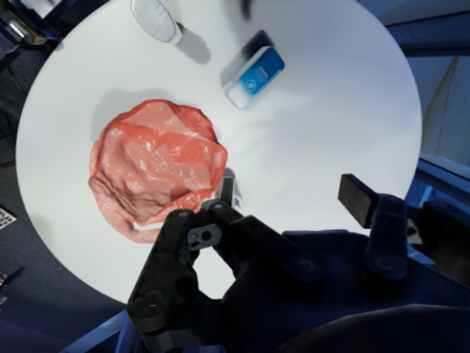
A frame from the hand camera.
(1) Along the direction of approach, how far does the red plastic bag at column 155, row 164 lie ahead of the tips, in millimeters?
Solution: Along the gripper's pointing direction, the red plastic bag at column 155, row 164 lies ahead of the fingertips by 239 mm.
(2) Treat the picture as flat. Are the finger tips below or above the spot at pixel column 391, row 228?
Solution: The finger tips appear above the spot at pixel column 391, row 228 in the picture.
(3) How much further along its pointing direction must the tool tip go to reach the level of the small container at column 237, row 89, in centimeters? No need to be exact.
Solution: The forward distance from the fingertips along the tool axis to the small container at column 237, row 89 is 19 cm.
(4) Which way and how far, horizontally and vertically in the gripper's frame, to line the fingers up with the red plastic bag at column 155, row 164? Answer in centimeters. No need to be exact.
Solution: The sideways and vertical offset from the gripper's axis to the red plastic bag at column 155, row 164 is 20 cm to the left and 8 cm down.
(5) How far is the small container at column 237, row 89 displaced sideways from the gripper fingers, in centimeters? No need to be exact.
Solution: The side offset from the fingertips to the small container at column 237, row 89 works out to 4 cm to the left.
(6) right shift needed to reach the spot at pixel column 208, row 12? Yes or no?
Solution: no
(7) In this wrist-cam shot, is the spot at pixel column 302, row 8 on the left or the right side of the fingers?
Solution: The spot at pixel column 302, row 8 is positioned to the gripper's right.
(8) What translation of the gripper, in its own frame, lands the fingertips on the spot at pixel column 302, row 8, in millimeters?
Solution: The TCP reaches the spot at pixel column 302, row 8 after a tool-frame translation of 64 mm to the right, 178 mm up and 257 mm forward.
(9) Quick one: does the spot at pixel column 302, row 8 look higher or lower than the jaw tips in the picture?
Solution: The spot at pixel column 302, row 8 is higher in the picture.
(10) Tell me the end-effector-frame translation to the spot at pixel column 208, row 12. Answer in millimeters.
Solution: In the end effector's own frame, reaching the spot at pixel column 208, row 12 takes a move of 81 mm to the left, 167 mm up and 234 mm forward.
